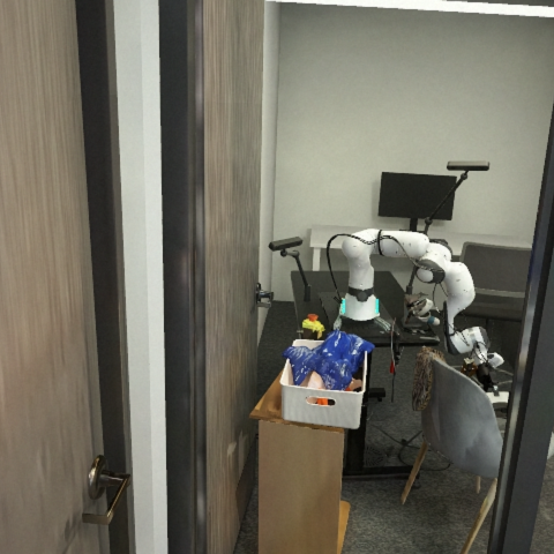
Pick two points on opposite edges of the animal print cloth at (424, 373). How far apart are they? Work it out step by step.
True size ~ 23.2 cm
Opposite edges: (412, 402), (435, 349)
Size in the image = sqrt((435 - 412)**2 + (402 - 349)**2) = 58 px
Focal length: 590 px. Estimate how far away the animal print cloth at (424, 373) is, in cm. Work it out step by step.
Distance from the camera = focal length * true size / size in the image = 590 * 23.2 / 58 = 236.0 cm
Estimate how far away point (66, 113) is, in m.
1.030
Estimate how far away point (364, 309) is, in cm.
261.3
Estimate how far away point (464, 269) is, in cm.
237.3
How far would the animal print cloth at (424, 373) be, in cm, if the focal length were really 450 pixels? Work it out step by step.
Distance from the camera = focal length * true size / size in the image = 450 * 23.2 / 58 = 180.0 cm
